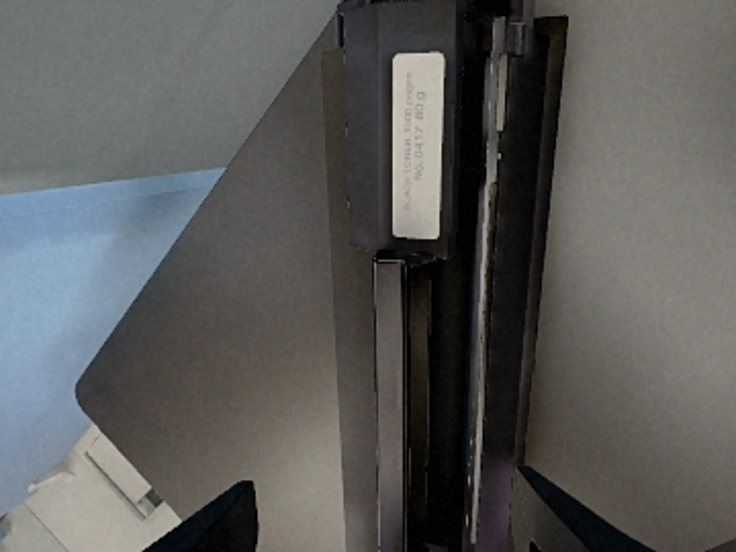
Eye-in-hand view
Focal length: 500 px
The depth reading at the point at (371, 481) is 18.1 centimeters.
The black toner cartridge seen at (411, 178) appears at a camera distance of 13.9 centimeters.
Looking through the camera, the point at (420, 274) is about 14.9 centimeters away.
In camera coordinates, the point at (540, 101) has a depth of 16.9 centimeters.
